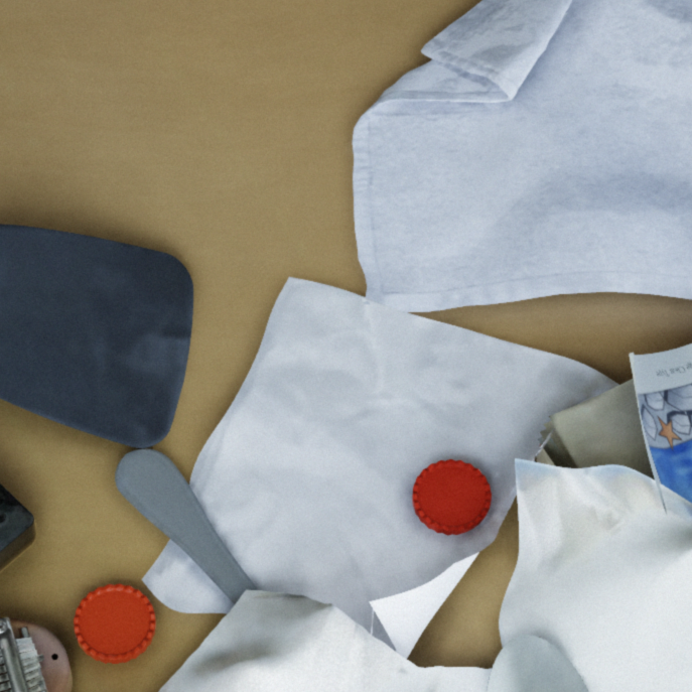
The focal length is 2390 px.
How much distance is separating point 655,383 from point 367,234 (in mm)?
155

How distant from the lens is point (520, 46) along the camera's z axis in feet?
3.484

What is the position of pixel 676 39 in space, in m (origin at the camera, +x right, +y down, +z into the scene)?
(0.148, -0.137, 1.067)

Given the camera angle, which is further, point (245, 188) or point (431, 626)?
point (245, 188)

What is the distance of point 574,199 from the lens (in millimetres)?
1025

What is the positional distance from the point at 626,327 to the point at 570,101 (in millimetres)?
114

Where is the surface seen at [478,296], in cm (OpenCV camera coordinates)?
(5.6, -2.1, 101.0)

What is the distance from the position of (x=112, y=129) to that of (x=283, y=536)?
0.214 meters

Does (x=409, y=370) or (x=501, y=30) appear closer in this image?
(x=409, y=370)

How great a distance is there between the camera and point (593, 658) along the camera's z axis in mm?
916

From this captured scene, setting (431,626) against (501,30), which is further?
(501,30)

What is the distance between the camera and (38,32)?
3.551 ft

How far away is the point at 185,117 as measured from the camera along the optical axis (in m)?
1.060

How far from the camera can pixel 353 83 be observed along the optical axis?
107.2 cm

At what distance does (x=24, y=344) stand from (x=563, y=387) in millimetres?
222

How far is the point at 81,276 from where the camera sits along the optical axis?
99.6cm

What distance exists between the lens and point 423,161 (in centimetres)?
104.9

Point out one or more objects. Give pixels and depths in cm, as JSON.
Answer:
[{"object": "utensil", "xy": [141, 476], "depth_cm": 96.6}, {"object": "red disc", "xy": [450, 496], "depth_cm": 96.2}, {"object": "spatula", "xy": [80, 311], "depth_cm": 98.9}, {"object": "white crumpled cloth", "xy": [671, 664], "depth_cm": 88.8}, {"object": "white towel", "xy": [625, 136], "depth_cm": 105.0}]
